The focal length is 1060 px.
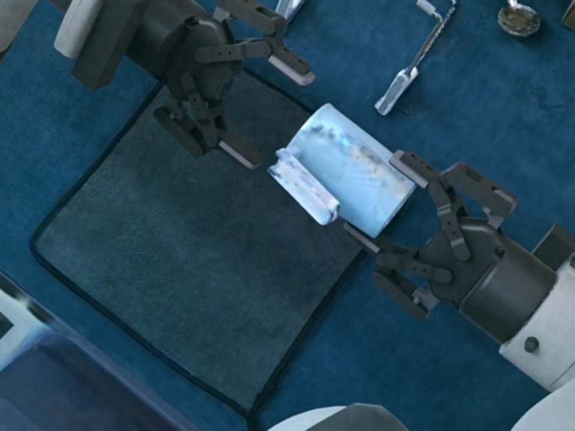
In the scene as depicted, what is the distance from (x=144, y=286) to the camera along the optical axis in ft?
3.58

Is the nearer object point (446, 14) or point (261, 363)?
point (261, 363)

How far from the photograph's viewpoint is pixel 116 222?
1104 mm

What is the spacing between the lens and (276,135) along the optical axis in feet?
3.68

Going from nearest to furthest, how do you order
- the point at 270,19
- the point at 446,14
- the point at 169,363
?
the point at 270,19, the point at 169,363, the point at 446,14

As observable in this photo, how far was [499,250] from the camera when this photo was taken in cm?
86.4

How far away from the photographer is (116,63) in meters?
0.89

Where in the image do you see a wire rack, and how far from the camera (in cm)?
[409,72], 106.6 cm

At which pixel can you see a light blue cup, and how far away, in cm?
(376, 191), 86.8 cm

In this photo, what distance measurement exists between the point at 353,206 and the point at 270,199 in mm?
241

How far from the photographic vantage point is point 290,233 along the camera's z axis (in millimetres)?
1101

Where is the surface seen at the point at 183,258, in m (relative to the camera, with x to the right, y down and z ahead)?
(-0.107, 0.044, 1.096)

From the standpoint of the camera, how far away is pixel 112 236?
1101 mm

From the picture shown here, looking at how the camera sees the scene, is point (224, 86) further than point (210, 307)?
No

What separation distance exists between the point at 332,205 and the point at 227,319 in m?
0.29

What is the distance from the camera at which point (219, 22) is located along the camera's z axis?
89.9 centimetres

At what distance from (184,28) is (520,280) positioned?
1.148 ft

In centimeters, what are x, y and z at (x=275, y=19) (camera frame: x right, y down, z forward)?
(-1.0, -16.2, 87.8)

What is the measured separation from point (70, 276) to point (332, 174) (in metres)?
0.35
